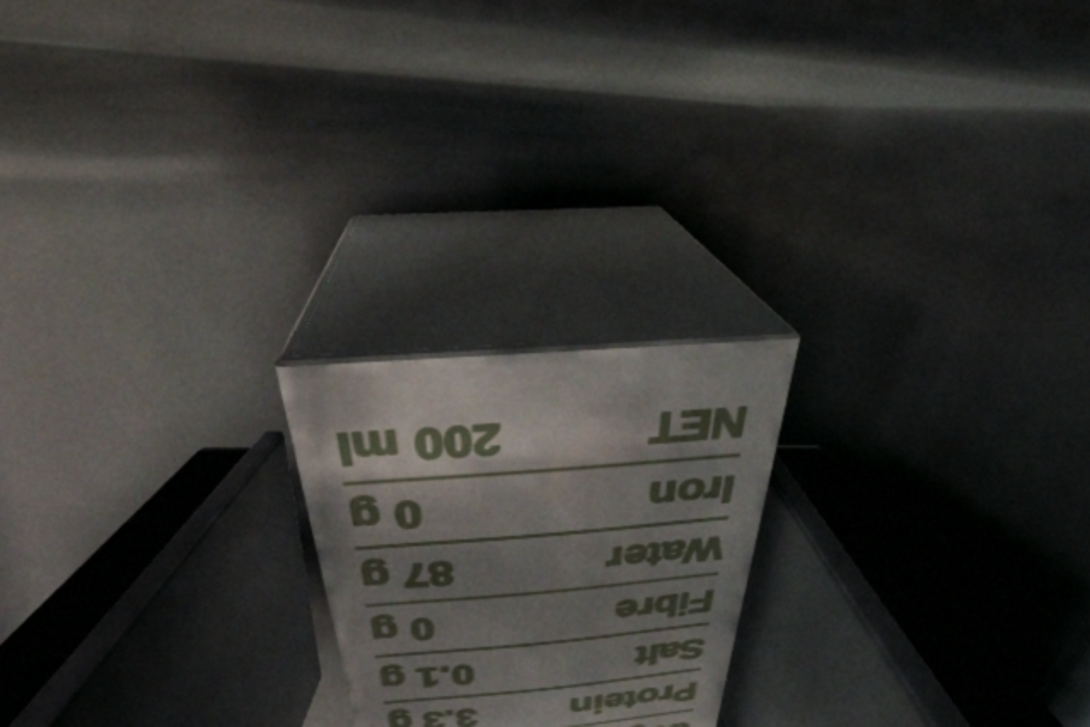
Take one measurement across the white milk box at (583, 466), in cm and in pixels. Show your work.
True span ≈ 3.7 cm
Edges: (297, 466), (772, 466)
Span in the image = 772 - 297 = 475 px
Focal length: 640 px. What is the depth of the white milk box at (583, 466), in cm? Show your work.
Depth = focal length * true span / span in the image = 640 * 3.7 / 475 = 5.0 cm
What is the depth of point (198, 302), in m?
0.07
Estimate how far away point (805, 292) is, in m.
0.07
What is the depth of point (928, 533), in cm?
6.1
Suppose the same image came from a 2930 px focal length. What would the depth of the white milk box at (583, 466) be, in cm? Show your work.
Depth = focal length * true span / span in the image = 2930 * 3.7 / 475 = 22.8 cm
